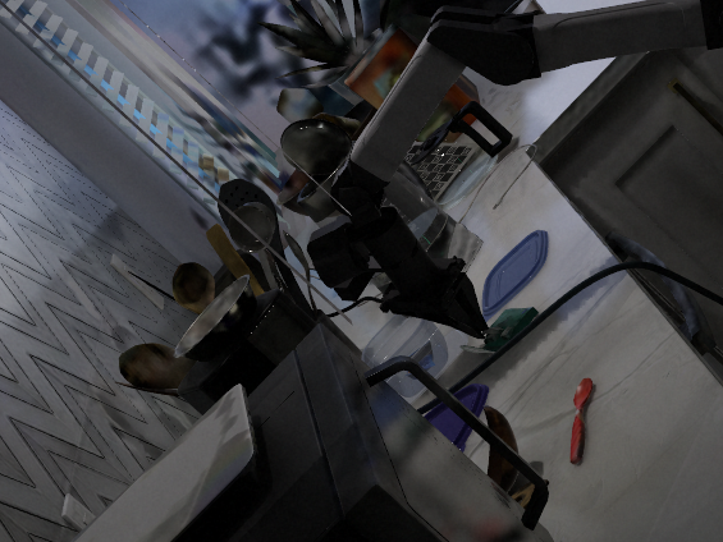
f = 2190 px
### depth check: the round metal bowl seen at column 228, row 304 vs the plant seen at column 343, row 51, which is farther
the plant

### Give an estimate of the distance between the spot at pixel column 721, row 217 and the plant seen at column 343, row 51.
around 1.01 metres

### Between the spot at pixel column 286, row 189 and the round metal bowl seen at column 228, row 304, what's the distance?
around 1.39 metres

### Depth reading at the spot at pixel column 721, row 217?
around 3.44 metres

